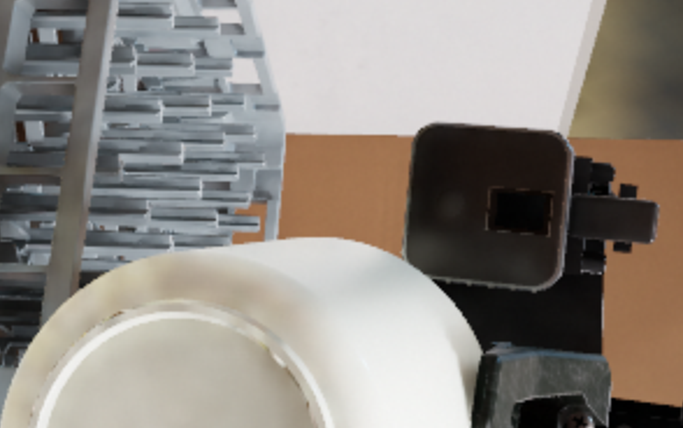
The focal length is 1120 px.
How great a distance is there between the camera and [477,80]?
1023 mm

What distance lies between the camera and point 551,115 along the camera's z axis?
42.54 inches

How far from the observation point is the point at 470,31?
0.943 metres

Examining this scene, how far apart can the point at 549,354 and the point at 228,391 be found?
10.5 centimetres

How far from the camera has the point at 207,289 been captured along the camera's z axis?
15.5 cm

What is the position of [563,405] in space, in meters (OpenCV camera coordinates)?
(0.051, 0.044, 0.257)

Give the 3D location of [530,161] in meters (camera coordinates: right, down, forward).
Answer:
(0.048, -0.013, 0.289)

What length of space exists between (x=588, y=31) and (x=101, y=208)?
53.2 centimetres

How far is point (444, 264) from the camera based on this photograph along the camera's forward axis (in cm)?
29.4

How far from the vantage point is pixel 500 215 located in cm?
31.4

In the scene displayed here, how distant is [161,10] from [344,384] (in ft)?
1.473

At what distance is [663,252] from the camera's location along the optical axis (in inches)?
42.23

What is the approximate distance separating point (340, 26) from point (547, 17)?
171mm

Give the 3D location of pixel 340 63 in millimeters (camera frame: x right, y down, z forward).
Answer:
(-1, -134, 1010)

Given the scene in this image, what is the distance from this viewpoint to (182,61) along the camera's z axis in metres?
0.621

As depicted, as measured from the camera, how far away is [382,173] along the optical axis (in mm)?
1131
